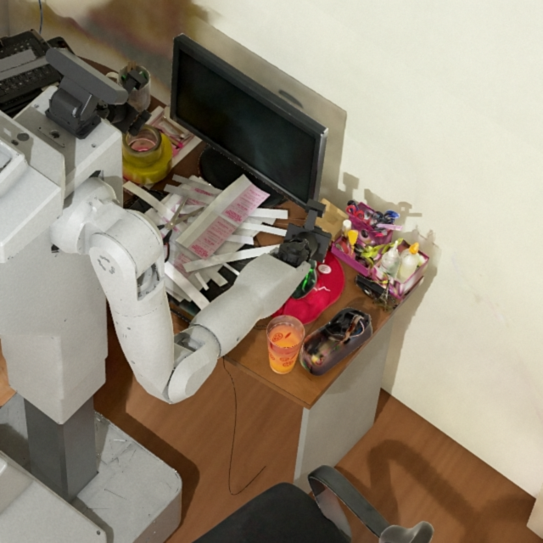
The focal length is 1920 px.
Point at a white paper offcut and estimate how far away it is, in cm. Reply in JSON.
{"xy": [200, 263], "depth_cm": 450.8}
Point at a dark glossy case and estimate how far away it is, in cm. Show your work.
Pixel: (317, 363)
Opposite edges: (303, 365), (368, 313)
Size in pixels = sqrt((368 - 303)^2 + (365 - 313)^2) = 83 px
Real size: about 19.3 cm
Distance from the camera = focal length * real size / size in pixels = 1920 * 19.3 / 83 = 446.5 cm
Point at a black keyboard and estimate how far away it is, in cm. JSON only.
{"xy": [13, 91], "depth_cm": 464.0}
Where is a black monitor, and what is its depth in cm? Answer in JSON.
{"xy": [296, 155], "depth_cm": 444.9}
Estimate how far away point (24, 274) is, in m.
3.695
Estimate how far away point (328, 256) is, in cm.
457.7
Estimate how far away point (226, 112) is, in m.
4.534
